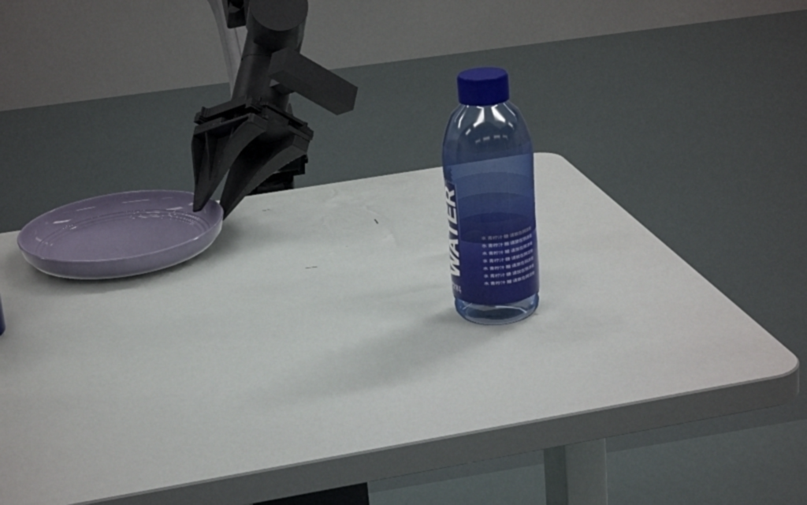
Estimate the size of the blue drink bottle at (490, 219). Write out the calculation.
Physical size ≈ 21.0 cm
Edge pixels: (483, 67), (495, 324)
Apparent size = sqrt((495 - 483)^2 + (324 - 67)^2) = 257 px
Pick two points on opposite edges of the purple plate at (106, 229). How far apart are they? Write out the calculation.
Physical size ≈ 19.7 cm
Edge pixels: (21, 251), (222, 217)
Apparent size = sqrt((222 - 21)^2 + (251 - 217)^2) = 204 px
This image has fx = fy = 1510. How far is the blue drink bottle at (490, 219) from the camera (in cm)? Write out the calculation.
Depth = focal length * physical size / apparent size = 1510 * 21.0 / 257 = 123.4 cm
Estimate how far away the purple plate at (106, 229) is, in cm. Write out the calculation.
Depth = focal length * physical size / apparent size = 1510 * 19.7 / 204 = 145.8 cm
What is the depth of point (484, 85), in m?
1.18
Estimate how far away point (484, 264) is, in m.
1.22
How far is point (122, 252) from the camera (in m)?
1.47
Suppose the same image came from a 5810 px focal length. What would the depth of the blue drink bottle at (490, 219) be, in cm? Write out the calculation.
Depth = focal length * physical size / apparent size = 5810 * 21.0 / 257 = 474.7 cm
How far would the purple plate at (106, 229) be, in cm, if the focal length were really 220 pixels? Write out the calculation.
Depth = focal length * physical size / apparent size = 220 * 19.7 / 204 = 21.2 cm
